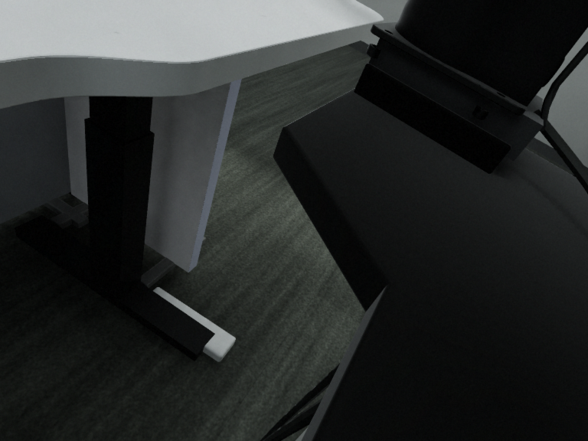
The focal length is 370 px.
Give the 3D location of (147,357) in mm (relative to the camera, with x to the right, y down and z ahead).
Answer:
(-309, 294, 830)

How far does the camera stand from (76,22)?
0.187 meters

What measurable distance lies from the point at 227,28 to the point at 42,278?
86.0 centimetres

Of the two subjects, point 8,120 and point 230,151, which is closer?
point 8,120

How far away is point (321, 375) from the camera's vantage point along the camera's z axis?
0.914 meters

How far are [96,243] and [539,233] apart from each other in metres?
0.807

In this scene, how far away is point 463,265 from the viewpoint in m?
0.136

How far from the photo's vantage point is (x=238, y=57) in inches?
9.09

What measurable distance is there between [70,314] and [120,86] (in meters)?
0.817

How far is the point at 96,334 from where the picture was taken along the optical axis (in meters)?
0.835

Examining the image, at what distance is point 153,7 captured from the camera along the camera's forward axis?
9.19 inches

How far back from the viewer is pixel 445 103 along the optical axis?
0.668 ft

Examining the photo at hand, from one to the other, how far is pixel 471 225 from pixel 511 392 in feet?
0.250

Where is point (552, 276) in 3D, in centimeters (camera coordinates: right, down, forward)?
(11.1, 2.4, 15.0)

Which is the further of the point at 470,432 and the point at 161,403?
the point at 161,403

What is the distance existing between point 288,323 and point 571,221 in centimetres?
85.8

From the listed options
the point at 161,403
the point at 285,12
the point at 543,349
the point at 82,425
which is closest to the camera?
the point at 543,349

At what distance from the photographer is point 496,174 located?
0.208 metres

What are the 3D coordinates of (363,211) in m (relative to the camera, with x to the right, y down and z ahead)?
(0.027, -0.003, 0.140)

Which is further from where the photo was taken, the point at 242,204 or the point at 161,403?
the point at 242,204

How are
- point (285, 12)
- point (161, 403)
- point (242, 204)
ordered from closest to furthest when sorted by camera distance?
point (285, 12), point (161, 403), point (242, 204)

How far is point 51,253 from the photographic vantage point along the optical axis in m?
0.908

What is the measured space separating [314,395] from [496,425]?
178mm
